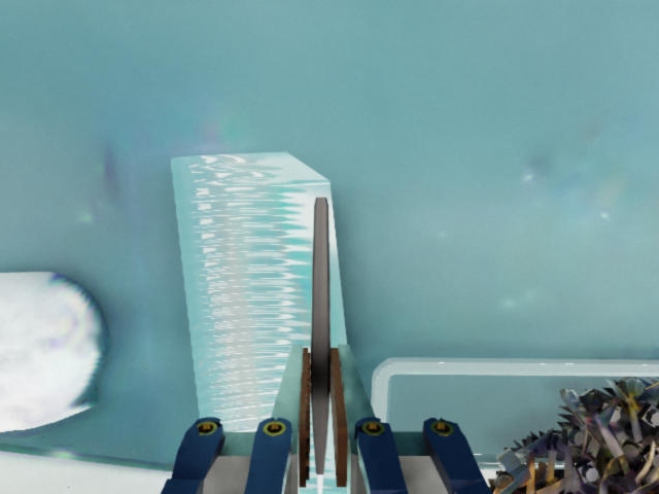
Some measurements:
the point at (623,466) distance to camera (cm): 19.6
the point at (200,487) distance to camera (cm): 9.7
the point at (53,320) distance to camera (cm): 17.2
